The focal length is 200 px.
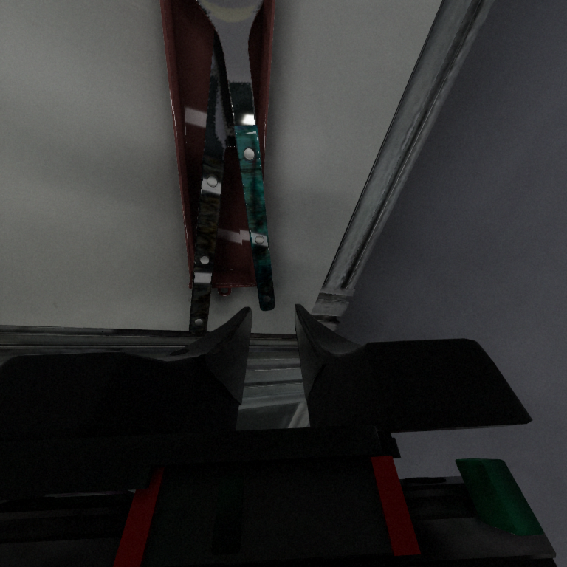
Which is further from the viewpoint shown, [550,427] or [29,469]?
[550,427]

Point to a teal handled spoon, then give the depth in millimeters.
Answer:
[229, 29], 89 millimeters

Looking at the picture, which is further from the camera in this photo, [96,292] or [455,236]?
[455,236]

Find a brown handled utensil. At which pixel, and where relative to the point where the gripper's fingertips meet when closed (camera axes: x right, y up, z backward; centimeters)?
(216,102), offset (-2.6, 10.7, 3.9)

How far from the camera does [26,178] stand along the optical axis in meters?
0.108

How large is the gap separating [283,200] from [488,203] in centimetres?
16.1

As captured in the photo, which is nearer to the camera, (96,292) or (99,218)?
(99,218)

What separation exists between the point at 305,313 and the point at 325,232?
8.6cm

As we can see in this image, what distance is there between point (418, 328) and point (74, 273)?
0.284 meters

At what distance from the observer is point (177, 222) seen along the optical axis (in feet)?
0.456

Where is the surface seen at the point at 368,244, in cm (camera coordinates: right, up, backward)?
(8.9, 4.1, -20.9)

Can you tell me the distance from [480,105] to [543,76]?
0.035 m

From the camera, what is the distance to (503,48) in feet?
0.522

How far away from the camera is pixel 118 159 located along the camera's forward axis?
0.377ft

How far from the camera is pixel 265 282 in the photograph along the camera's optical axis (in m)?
0.144

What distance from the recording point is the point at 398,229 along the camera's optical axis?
0.229 meters

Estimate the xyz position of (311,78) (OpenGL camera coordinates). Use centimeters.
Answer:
(1.7, 12.5, -12.2)

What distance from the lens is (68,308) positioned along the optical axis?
146mm

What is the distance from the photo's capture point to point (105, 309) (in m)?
0.154
